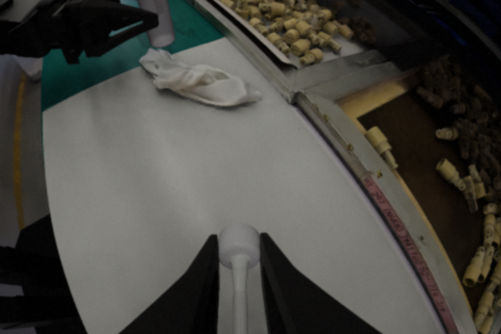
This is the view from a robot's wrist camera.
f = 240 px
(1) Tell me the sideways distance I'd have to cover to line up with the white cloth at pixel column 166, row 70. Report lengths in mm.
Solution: 77 left
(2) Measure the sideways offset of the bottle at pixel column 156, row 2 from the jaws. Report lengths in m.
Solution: 0.075 left
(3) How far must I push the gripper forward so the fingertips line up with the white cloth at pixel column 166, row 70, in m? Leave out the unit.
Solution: 0.200
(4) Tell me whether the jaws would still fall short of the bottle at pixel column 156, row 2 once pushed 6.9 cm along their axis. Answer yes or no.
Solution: yes
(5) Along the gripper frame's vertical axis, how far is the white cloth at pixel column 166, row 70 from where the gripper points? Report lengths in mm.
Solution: 58 up
